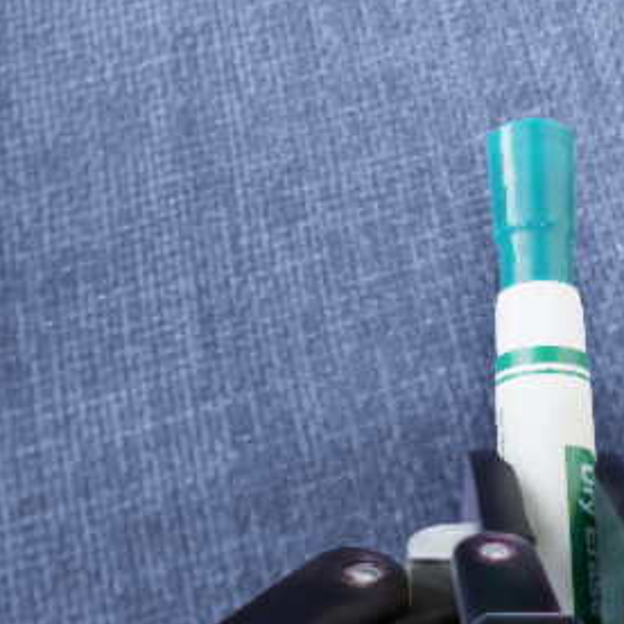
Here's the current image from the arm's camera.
How far does the camera sit from point (618, 141) (cm)?
approximately 23.2 cm
At what distance from the camera does point (91, 30) appear (cm)?
approximately 25.0 cm
Point (175, 322) is how far from the camera (cm)?
approximately 22.0 cm
Where along the depth axis is point (541, 12), counting from the camera (cm)?
approximately 24.7 cm
Is the gap between the camera and point (267, 161) smaller than 40 cm? Yes or no?
yes
Estimate the distance between the camera and point (261, 78). Give it in cm.
approximately 24.3 cm
is the camera less than 10 cm away from point (480, 186)
Yes or no?
no
